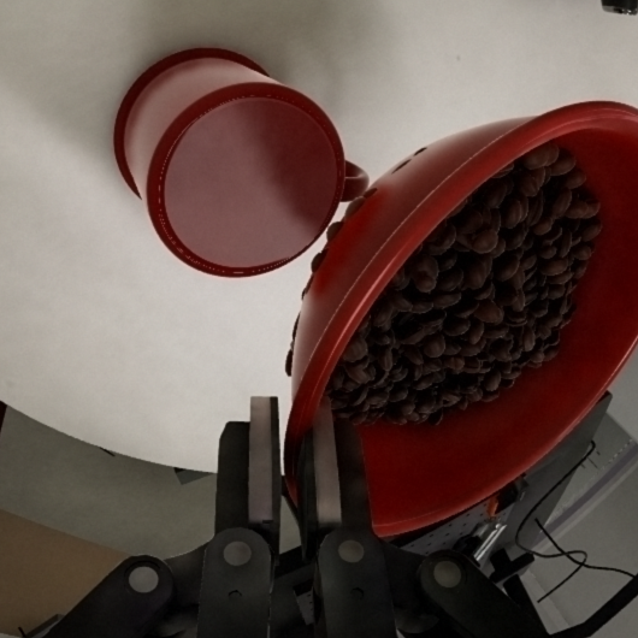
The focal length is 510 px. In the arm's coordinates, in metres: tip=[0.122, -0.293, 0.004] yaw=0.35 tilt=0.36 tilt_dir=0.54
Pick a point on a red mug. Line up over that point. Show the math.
Red mug: at (206, 163)
Where the gripper would land: (203, 257)
Offset right in the picture ≈ 0.003 m
Offset up in the picture ≈ 0.038 m
Picture right, in the arm's axes = (cos(yaw), sin(yaw)) = (cos(0.35), sin(0.35)) = (0.939, 0.343)
Picture up, in the arm's axes = (-sin(yaw), cos(yaw)) = (-0.343, 0.939)
Move = offset right * picture right + offset up * picture up = 0.003 * (0.939, 0.343) + 0.038 * (-0.343, 0.939) = (-0.010, 0.037) m
Goal = tip + move = (0.122, -0.293) + (-0.010, 0.037) = (0.112, -0.256) m
Length of the move = sqrt((-0.010)^2 + 0.037^2) = 0.038 m
Already lined up (within 0.02 m)? 0.038 >= 0.02, so no
